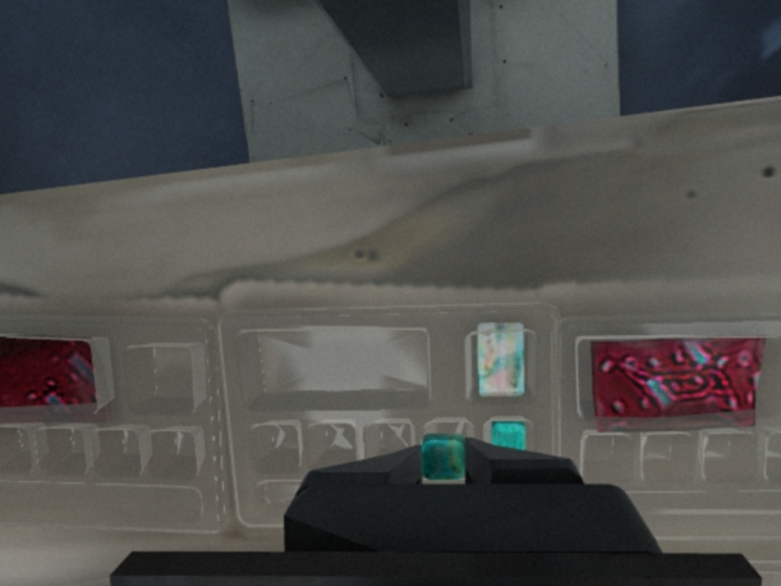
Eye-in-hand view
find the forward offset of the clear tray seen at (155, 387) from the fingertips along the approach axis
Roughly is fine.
6 cm
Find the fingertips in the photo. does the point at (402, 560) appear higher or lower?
Lower
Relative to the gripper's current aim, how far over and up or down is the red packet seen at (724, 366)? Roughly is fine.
Right by 12 cm, then up by 2 cm
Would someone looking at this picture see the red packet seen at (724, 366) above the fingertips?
Yes
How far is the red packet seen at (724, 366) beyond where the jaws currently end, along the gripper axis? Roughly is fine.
4 cm
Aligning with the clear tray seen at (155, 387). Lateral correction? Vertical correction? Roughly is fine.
Left by 14 cm, then up by 0 cm
